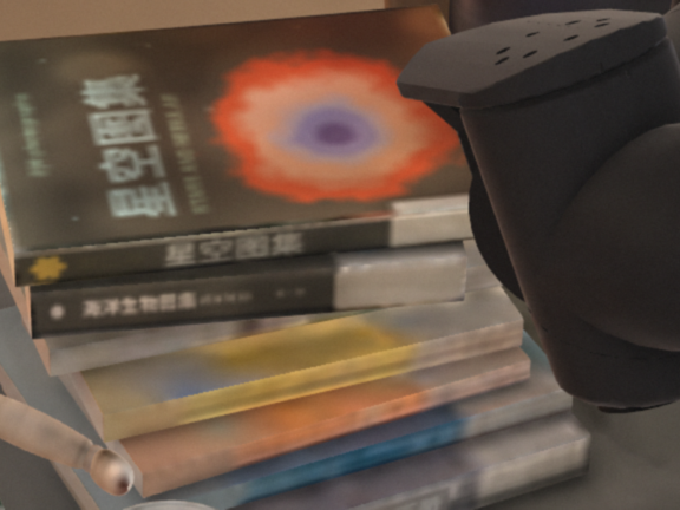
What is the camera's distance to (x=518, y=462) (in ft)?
5.44

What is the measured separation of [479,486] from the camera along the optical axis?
1655 millimetres

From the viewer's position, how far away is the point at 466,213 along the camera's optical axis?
1594mm

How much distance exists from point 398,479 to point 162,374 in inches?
4.84

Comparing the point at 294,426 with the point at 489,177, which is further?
the point at 294,426

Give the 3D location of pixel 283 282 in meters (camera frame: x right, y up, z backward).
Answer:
(-0.026, -0.013, -1.586)

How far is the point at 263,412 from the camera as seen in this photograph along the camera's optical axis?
1.63 meters

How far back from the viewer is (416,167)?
1.61m

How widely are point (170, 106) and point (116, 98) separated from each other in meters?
0.03

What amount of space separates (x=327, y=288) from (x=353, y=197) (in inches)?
1.71

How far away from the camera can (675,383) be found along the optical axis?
46.20 inches

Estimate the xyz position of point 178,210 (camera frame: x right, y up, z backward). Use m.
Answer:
(-0.074, 0.020, -1.581)

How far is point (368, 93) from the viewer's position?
5.445 ft

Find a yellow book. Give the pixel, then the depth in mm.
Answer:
(236,365), 1628 mm

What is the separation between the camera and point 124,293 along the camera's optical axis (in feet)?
5.16

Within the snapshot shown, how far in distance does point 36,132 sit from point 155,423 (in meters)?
0.15
